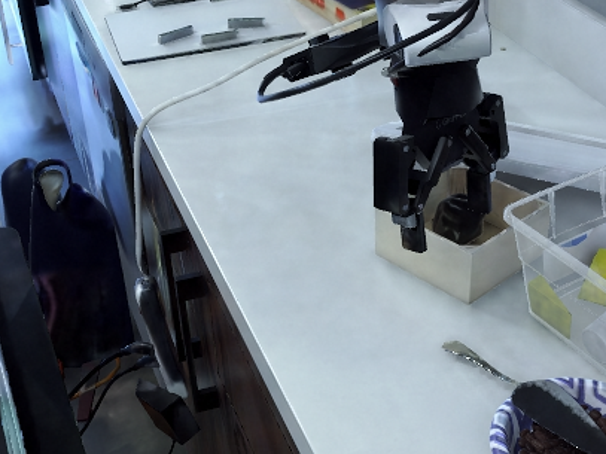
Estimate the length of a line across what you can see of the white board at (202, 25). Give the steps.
Real size: about 29.6 cm
Endpoints: (113, 40), (291, 12)
Size in pixels = sqrt((291 - 113)^2 + (40 - 12)^2) = 180 px
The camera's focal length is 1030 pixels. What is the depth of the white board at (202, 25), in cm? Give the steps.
Depth = focal length * real size / size in pixels = 1030 * 29.6 / 180 = 169.4 cm
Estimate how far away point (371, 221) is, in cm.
118.6
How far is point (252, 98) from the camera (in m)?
1.46
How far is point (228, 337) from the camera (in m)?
1.22
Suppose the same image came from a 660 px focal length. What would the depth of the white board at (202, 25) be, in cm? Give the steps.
Depth = focal length * real size / size in pixels = 660 * 29.6 / 180 = 108.5 cm
